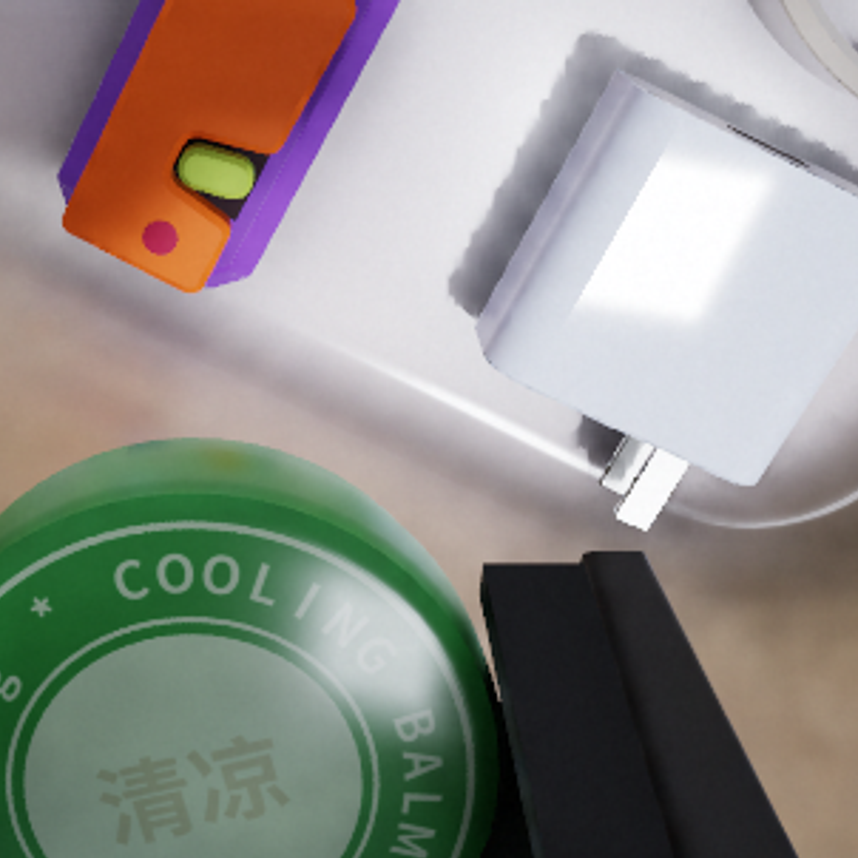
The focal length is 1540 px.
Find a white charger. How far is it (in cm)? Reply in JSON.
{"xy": [654, 208], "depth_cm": 21.7}
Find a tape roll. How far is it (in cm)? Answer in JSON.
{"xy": [819, 38], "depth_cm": 21.0}
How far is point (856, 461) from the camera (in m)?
0.258
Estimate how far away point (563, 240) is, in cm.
22.2
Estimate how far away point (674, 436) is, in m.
0.230
